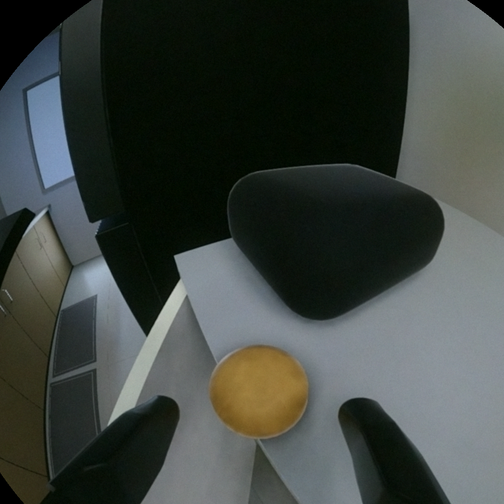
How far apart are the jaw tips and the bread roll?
0.6 in

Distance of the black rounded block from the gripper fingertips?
4.0 in

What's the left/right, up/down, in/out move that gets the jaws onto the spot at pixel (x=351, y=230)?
2.0 in to the right, 3.1 in up and 1.9 in forward

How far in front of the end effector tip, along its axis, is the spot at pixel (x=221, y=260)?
6.5 in

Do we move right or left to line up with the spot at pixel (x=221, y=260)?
Left

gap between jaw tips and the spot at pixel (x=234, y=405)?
0.7 in

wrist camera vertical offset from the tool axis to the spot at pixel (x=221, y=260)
2.3 in up

